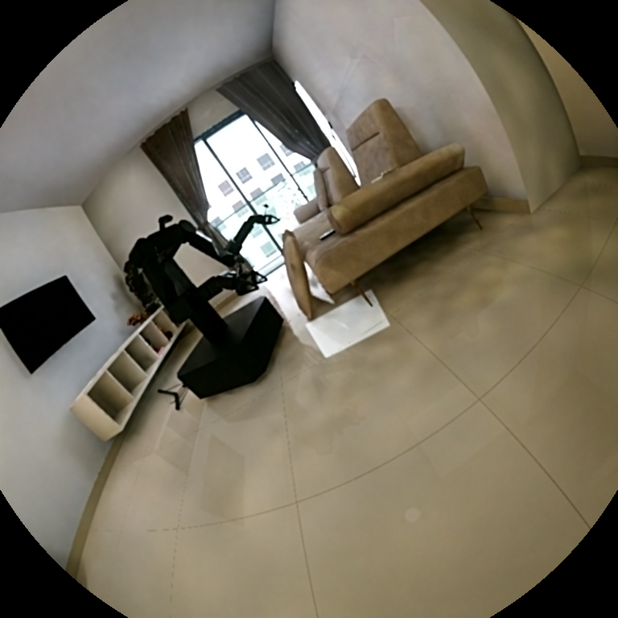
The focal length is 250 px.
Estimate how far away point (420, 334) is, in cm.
87.5
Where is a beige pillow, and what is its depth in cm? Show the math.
Location: (297, 277)
Edges: (288, 235), (308, 317)
Apparent span = sqrt((308 - 288)**2 + (317 - 235)**2) = 84 px
Real span ~ 50.4 cm
Depth = focal length * real span / apparent span = 250 * 50.4 / 84 = 150.0 cm
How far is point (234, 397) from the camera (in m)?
1.252
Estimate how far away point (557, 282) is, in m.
0.580
